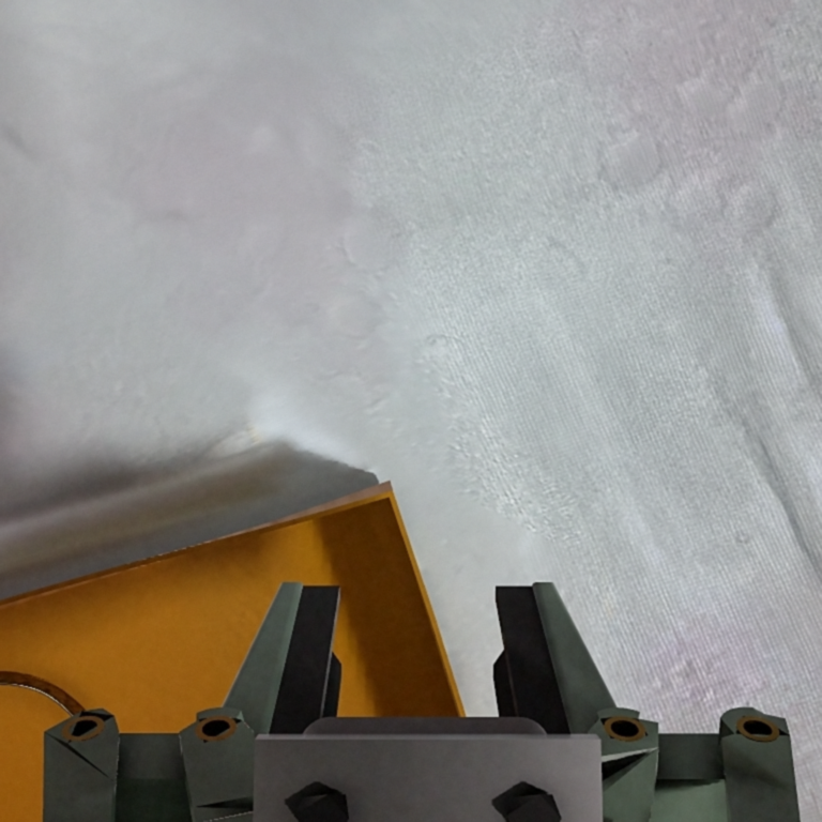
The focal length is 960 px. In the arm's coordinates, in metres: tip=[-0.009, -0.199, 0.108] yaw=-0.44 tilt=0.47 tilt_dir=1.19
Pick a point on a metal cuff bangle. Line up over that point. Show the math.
Metal cuff bangle: pixel (30, 682)
Spot straight below the gripper: (426, 613)
Offset right in the picture ≈ -0.127 m
Offset up in the picture ≈ -0.021 m
Picture right, in the arm's axes = (cos(yaw), sin(yaw)) = (cos(-0.44), sin(-0.44)) = (0.905, -0.426)
Picture up, in the arm's axes = (-sin(yaw), cos(yaw)) = (0.426, 0.905)
Move = offset right × picture right + offset up × picture up = -0.127 × (0.905, -0.426) + (-0.021) × (0.426, 0.905) = (-0.124, 0.035) m
Target = tip + move = (-0.009, -0.199) + (-0.124, 0.035) = (-0.133, -0.164) m
Distance to move = √((-0.124)² + 0.035²) = 0.129 m
Already lined up (within 0.02 m)? 0.129 ≥ 0.02, so no
